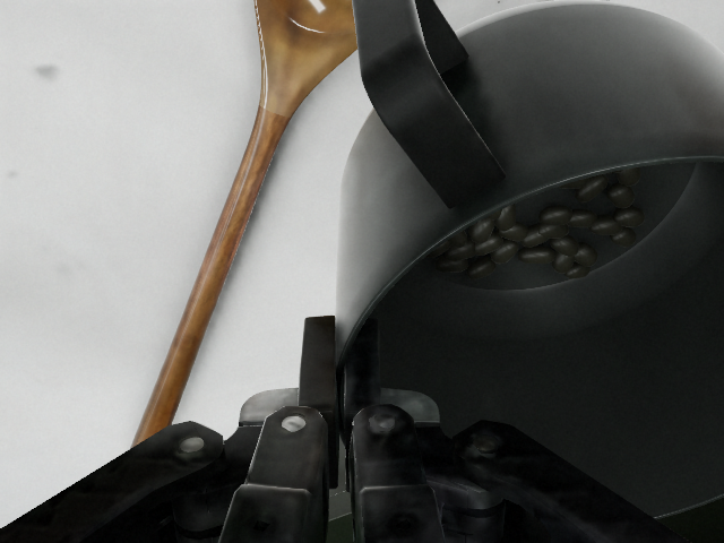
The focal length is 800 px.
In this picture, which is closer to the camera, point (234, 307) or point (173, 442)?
point (173, 442)

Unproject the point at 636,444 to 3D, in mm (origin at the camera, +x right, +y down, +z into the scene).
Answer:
(80, 50, 235)

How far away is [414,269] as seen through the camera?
0.26 meters

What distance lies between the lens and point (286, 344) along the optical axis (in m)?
0.38

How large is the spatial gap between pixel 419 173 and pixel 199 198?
17.9cm

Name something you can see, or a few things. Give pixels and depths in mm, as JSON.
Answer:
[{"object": "wooden spoon", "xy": [328, 35], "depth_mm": 270}, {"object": "dried bean", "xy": [510, 246], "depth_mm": 255}]

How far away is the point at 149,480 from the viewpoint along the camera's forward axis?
5.29 inches

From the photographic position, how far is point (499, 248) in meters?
0.26

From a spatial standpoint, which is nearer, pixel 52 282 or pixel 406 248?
pixel 406 248

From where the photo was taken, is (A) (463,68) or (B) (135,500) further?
(A) (463,68)

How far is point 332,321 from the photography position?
0.606 feet

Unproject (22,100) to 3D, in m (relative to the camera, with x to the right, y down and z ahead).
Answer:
(-0.126, -0.064, 0.299)

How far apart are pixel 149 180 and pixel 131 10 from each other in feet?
0.23

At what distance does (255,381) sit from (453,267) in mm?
170

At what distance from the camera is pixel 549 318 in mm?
272

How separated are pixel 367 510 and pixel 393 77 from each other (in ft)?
0.23

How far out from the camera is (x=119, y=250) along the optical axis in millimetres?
345

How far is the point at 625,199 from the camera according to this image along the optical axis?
0.24 meters
